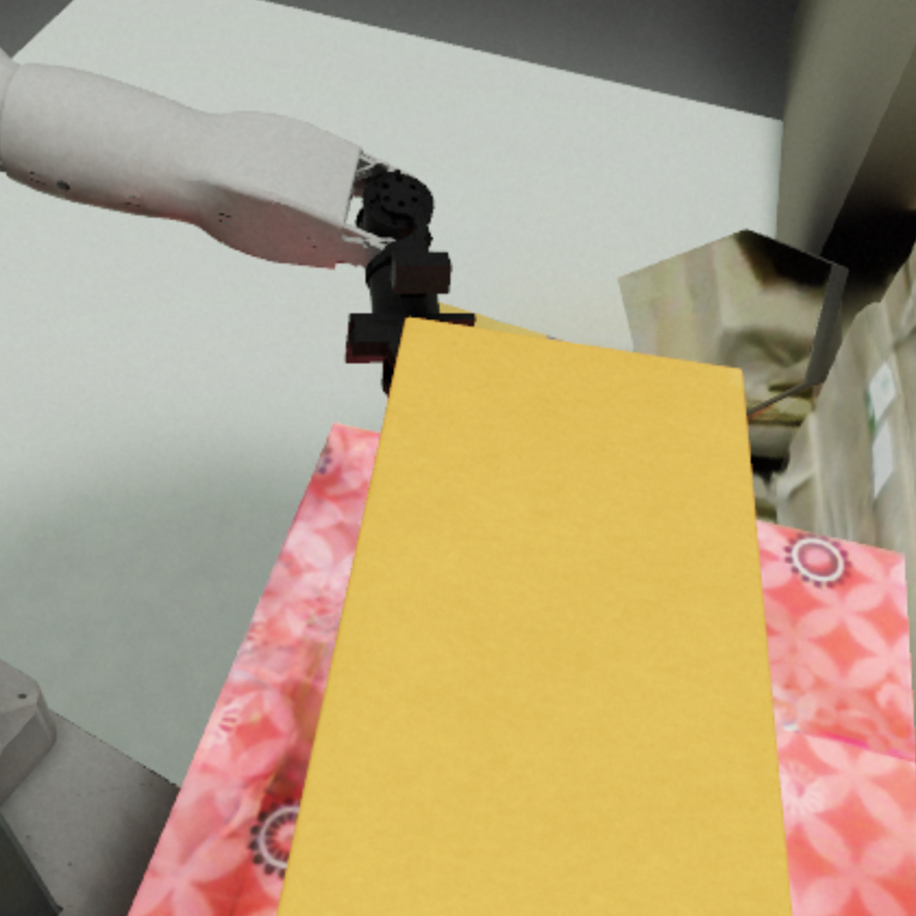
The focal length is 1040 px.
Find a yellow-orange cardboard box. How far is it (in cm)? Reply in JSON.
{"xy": [492, 660], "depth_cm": 53.7}
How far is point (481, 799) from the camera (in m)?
0.49
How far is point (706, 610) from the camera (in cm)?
57.4
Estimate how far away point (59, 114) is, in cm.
81.6
